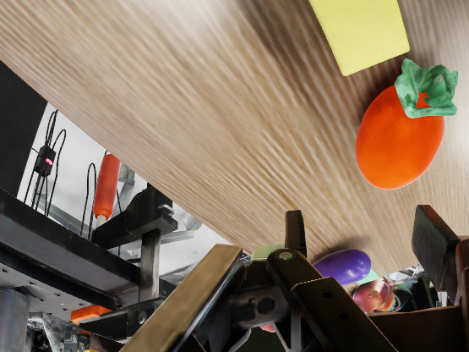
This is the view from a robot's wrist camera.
[INFO] end effector advance needed to reach the red tomato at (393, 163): 1.8 centimeters
[INFO] the red tomato left-right relation to gripper: right
[INFO] required fingertip move to reach point (214, 139): left by 7.1 centimeters, up by 2.6 centimeters, forward by 5.4 centimeters
[INFO] hand lateral shift for point (209, 195): left by 8.0 centimeters
[INFO] gripper approach distance point (209, 195): 8.3 centimeters
